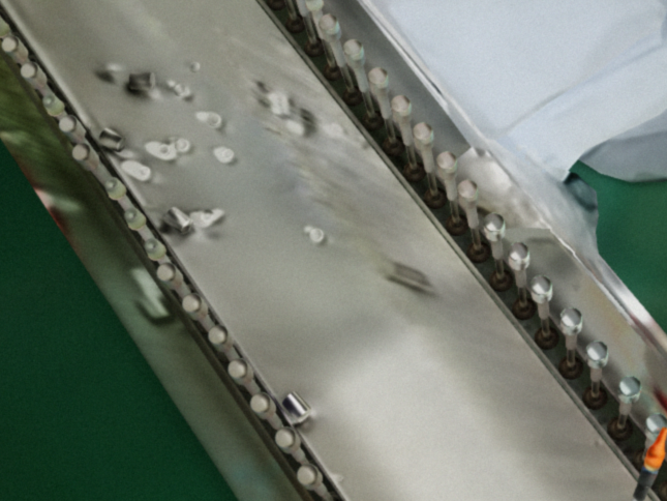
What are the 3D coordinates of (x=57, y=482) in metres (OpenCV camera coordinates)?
(-0.381, 0.320, 1.858)

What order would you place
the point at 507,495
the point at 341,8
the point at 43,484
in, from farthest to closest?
the point at 341,8 > the point at 43,484 > the point at 507,495

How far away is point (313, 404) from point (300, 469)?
24.3 cm

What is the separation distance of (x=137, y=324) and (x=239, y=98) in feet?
1.195

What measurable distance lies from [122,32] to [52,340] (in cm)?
47.3

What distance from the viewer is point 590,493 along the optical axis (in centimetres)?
168.6

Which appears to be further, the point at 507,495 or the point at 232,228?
the point at 232,228

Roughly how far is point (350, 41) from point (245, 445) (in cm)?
54.6

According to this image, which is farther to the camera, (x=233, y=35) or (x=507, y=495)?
(x=233, y=35)

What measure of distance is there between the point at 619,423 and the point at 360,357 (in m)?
0.353

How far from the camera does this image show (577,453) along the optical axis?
1.705 meters

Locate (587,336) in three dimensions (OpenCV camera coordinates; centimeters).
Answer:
(33.6, 11.4, 175.9)

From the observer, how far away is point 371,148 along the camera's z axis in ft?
6.217

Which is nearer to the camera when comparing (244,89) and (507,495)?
(507,495)

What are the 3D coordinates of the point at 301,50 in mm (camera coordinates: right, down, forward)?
(-47, -293, 1951)

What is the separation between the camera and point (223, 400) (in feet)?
5.891

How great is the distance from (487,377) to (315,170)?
387 mm

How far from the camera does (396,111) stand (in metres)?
1.679

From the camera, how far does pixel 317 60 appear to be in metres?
2.000

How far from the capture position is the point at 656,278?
183.8 centimetres

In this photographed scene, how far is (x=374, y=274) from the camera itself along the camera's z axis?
5.999 ft

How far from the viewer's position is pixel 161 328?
1844mm

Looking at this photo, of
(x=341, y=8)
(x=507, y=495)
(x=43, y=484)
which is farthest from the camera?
(x=341, y=8)
